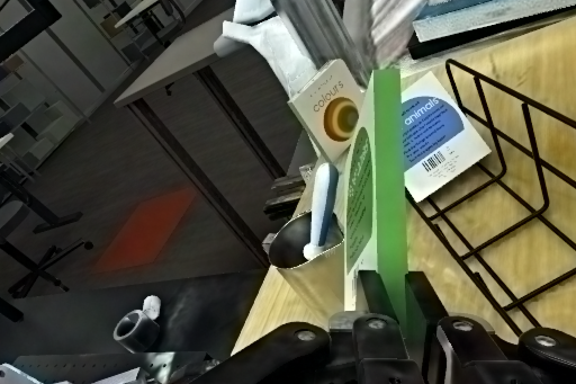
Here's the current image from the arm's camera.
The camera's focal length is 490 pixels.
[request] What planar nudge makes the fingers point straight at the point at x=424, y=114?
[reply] Lining the jaws up with the point at x=424, y=114 requires a translation of 8.6 cm to the right and 3.0 cm up.
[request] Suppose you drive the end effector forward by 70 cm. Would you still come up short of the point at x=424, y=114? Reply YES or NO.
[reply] NO.
